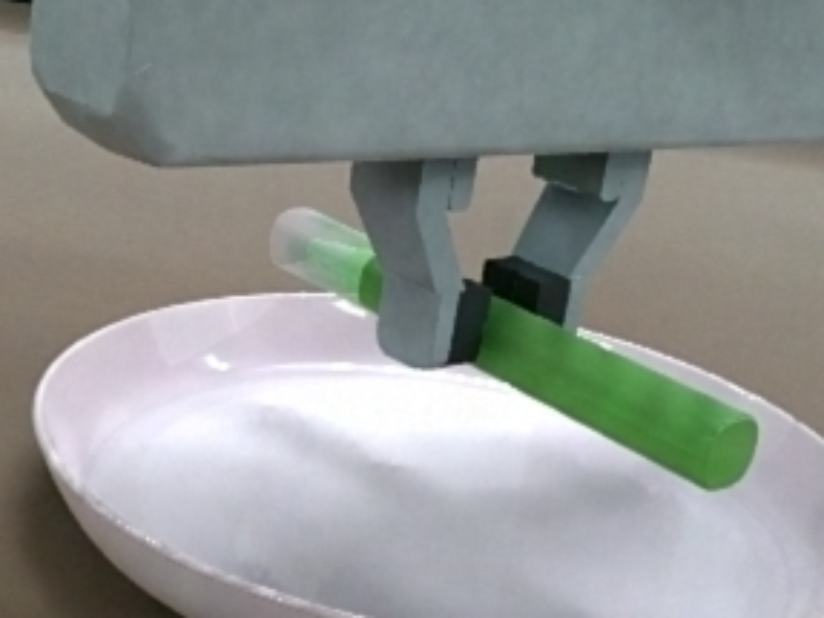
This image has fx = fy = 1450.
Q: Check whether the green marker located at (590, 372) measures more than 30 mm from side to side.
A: no
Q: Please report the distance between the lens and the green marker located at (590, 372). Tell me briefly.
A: I'd estimate 279 mm.
